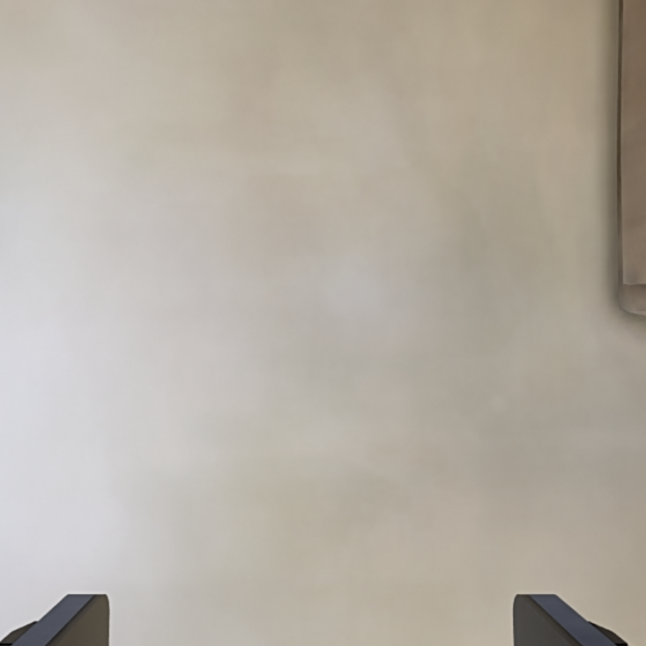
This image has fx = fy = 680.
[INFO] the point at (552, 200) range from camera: 36.4 cm
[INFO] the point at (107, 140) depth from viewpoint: 36.0 cm
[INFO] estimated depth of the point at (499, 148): 36.5 cm
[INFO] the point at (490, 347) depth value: 35.8 cm
